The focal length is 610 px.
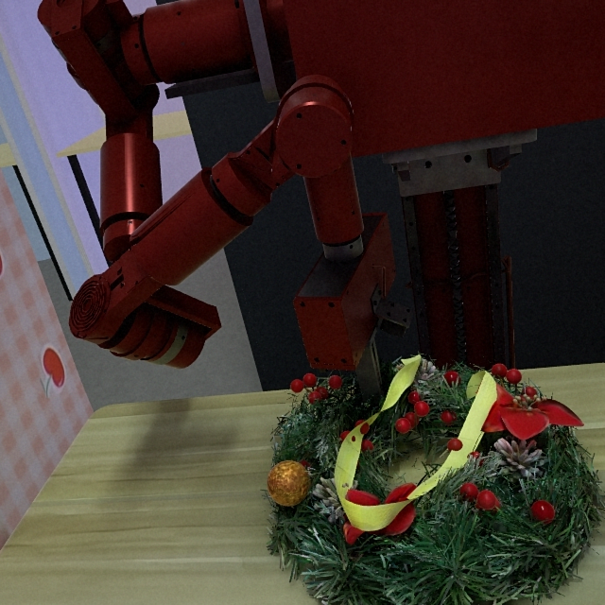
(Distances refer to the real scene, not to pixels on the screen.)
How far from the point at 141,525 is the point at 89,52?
487mm

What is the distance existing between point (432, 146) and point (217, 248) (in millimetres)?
268

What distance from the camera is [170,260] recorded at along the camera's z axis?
499mm

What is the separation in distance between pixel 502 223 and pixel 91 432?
1.16 meters

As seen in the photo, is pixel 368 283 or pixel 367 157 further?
pixel 367 157

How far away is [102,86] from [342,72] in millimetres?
269

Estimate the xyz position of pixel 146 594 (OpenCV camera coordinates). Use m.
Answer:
(-0.138, 0.257, 0.536)

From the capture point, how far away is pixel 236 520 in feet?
1.94

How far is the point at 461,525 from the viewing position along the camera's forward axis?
468 millimetres

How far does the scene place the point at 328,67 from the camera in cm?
60.0

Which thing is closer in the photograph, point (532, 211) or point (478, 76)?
point (478, 76)

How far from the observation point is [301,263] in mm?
1667

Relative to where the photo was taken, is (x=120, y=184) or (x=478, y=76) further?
(x=120, y=184)

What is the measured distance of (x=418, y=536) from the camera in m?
0.48

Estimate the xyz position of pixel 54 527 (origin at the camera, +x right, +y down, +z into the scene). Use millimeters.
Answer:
(-258, 234, 631)

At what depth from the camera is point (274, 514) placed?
0.57 m

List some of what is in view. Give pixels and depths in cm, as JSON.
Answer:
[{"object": "yellow ribbon", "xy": [378, 517], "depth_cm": 46.5}, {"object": "green wreath", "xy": [435, 542], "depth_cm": 47.3}, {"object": "mottled gold ornament", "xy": [283, 476], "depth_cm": 52.5}]

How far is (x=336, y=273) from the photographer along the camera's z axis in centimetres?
53.1
